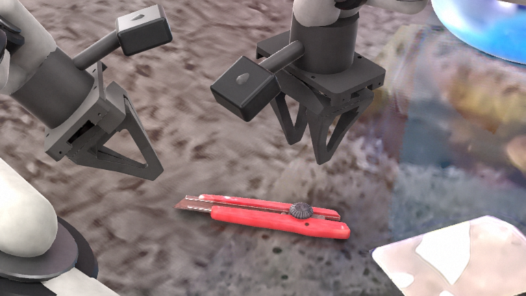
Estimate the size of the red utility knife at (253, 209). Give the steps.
Actual size: about 15.5 cm
Opposite edges: (184, 198), (347, 226)
Size in pixels = sqrt((347 - 184)^2 + (226 - 198)^2) = 165 px
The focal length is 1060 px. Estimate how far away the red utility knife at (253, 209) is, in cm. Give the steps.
Distance from the camera = focal length * actual size / size in pixels = 1060 * 15.5 / 165 = 99.6 cm
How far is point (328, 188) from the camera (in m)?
1.04
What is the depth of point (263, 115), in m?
1.14
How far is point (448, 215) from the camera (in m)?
1.02
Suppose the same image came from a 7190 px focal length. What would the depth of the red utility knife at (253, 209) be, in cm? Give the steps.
Distance from the camera = focal length * actual size / size in pixels = 7190 * 15.5 / 165 = 675.4 cm
